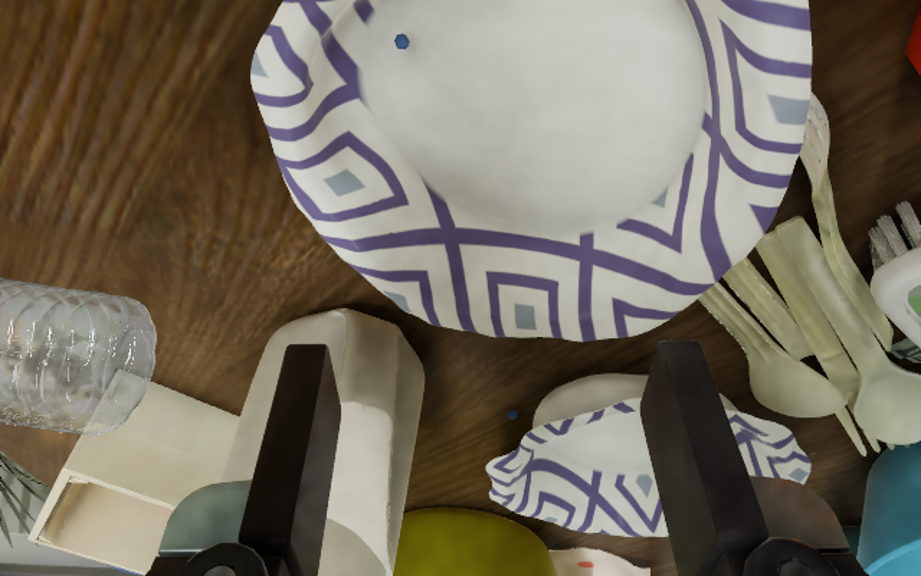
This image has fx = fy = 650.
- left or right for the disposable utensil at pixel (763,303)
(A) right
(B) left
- A
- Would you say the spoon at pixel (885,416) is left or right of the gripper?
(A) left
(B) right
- B
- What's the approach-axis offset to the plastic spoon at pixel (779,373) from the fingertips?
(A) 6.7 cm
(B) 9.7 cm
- B
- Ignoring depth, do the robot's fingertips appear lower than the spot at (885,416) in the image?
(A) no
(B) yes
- A
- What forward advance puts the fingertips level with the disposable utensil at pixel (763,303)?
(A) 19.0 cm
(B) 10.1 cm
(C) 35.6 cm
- B
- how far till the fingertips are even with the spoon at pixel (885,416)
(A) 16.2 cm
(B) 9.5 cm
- B
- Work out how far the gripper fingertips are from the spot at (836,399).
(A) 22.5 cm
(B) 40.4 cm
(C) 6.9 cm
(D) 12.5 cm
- A
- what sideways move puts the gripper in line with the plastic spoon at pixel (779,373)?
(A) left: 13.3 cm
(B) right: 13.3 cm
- B
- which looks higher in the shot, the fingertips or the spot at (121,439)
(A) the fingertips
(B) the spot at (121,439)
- A
